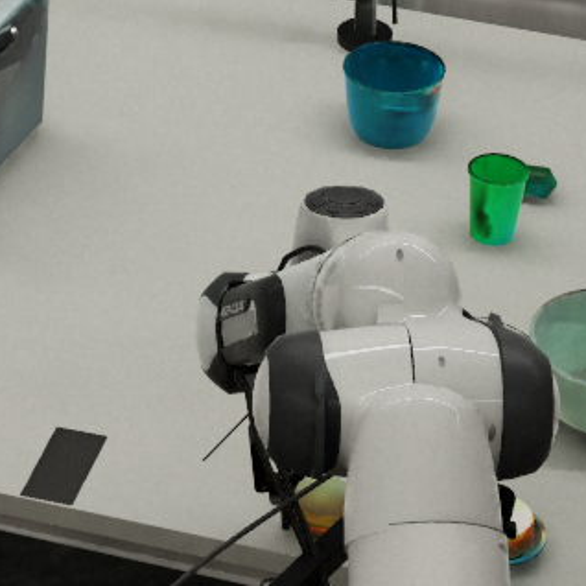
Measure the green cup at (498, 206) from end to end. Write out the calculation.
Physical size ≈ 9.2 cm
Opposite edges: (498, 153), (498, 245)
Apparent size = 245 - 153 = 92 px
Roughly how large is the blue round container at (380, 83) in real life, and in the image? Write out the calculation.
Physical size ≈ 9.7 cm
Opposite edges: (346, 94), (439, 94)
Apparent size = 439 - 346 = 93 px
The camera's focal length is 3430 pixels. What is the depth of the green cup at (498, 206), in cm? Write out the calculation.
Distance from the camera = focal length × physical size / apparent size = 3430 × 9.2 / 92 = 343.0 cm
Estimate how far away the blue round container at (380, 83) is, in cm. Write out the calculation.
Distance from the camera = focal length × physical size / apparent size = 3430 × 9.7 / 93 = 357.8 cm
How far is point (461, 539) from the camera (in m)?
2.289
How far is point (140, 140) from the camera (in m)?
3.627
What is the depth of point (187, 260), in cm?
343.7
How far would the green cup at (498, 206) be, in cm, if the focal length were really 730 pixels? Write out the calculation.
Distance from the camera = focal length × physical size / apparent size = 730 × 9.2 / 92 = 73.0 cm
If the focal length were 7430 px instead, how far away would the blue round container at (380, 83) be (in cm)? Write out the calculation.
Distance from the camera = focal length × physical size / apparent size = 7430 × 9.7 / 93 = 775.0 cm
